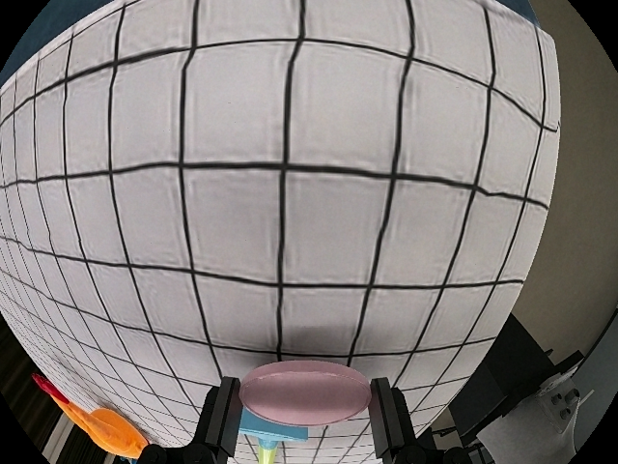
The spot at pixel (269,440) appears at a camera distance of five inches.
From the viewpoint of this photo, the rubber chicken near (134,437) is seven inches away.
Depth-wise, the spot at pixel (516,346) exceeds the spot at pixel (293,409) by six inches.
